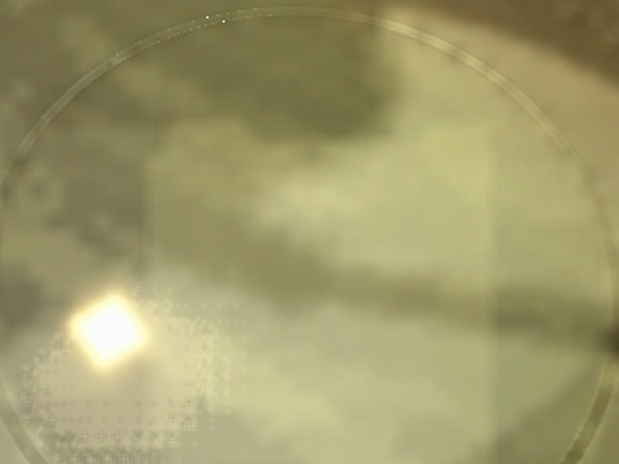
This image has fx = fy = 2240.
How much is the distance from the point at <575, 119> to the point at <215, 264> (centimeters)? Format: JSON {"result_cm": 4.7}
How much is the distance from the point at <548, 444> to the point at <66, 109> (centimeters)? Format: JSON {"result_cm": 6.8}
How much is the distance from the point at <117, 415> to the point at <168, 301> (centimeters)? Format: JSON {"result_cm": 1.5}
